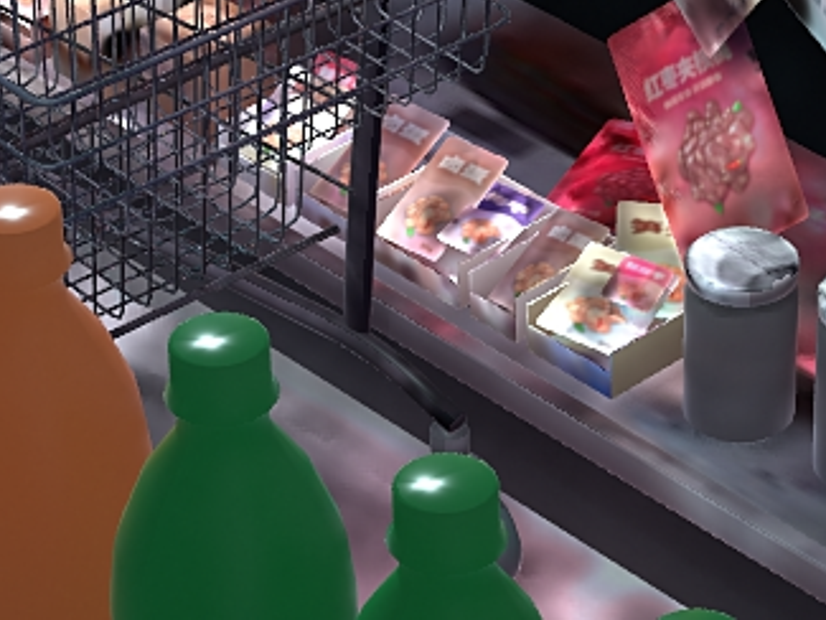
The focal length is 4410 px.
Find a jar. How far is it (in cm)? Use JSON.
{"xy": [758, 351], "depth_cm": 337.6}
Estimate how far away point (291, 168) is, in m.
3.715
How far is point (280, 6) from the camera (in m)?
3.031
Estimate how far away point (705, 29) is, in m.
3.415
